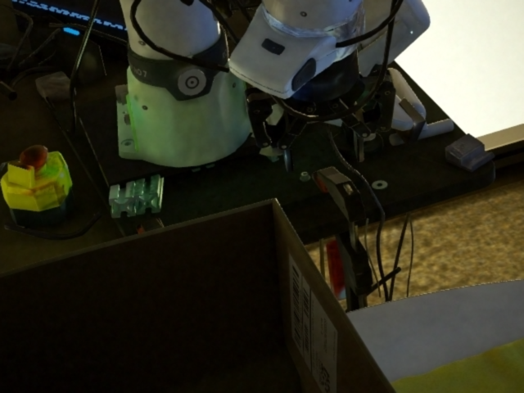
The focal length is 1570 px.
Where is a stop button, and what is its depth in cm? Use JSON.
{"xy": [32, 176], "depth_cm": 186.5}
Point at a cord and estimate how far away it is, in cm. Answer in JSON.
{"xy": [381, 211], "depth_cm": 184.2}
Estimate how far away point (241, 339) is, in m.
1.627
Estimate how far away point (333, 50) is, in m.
1.360
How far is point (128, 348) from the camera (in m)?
1.587
